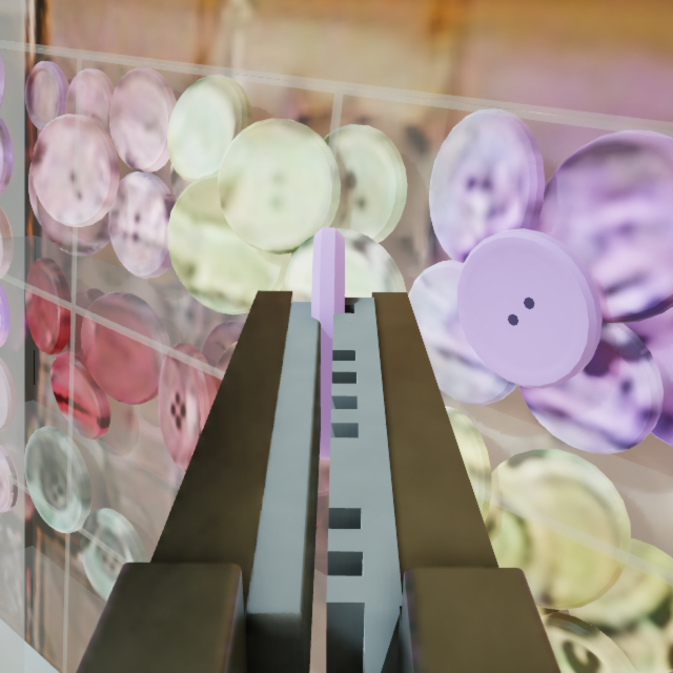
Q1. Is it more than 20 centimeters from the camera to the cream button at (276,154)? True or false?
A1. false

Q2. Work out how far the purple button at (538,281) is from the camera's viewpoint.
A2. about 11.1 centimeters

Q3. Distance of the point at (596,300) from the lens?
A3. about 10.6 centimeters

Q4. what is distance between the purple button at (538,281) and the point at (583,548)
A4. about 4.1 centimeters

